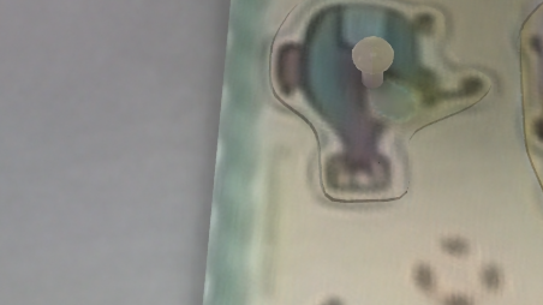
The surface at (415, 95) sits thirty centimetres from the camera.
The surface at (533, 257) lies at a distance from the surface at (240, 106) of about eight centimetres.
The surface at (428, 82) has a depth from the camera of thirty-one centimetres.
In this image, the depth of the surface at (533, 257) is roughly twenty-seven centimetres.
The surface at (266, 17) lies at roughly thirty-two centimetres from the camera.
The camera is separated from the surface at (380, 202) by twenty-nine centimetres.
